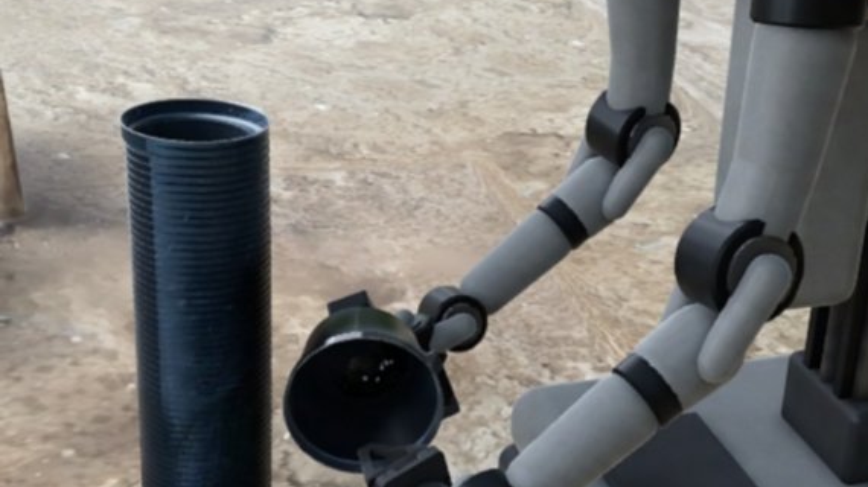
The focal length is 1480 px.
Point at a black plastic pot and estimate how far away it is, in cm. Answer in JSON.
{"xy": [352, 376], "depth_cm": 142.8}
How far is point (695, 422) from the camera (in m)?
1.654
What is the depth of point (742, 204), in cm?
115.6
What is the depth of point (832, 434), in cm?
156.8
